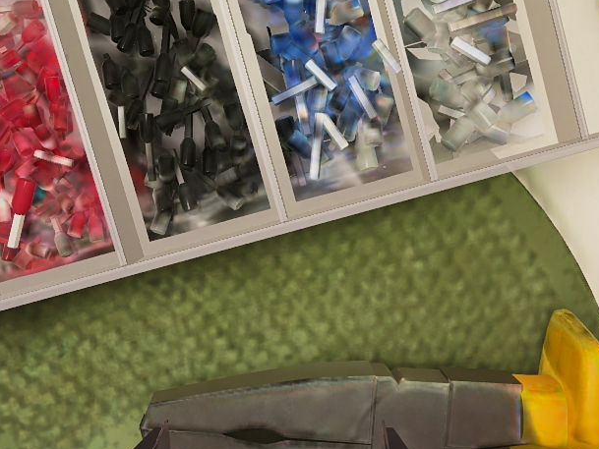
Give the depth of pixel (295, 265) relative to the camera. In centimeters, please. The camera is separated from pixel (295, 265) by 20.6 cm.
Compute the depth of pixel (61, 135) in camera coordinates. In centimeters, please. The distance between the lens and pixel (61, 135) is 19.1 cm.
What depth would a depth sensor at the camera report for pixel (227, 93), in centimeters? The camera is separated from pixel (227, 93) by 19.3 cm.
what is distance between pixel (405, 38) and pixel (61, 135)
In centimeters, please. The distance separating pixel (405, 38) and pixel (61, 135) is roughly 8.1 cm.
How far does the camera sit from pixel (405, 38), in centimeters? The depth of pixel (405, 38) is 19.9 cm.
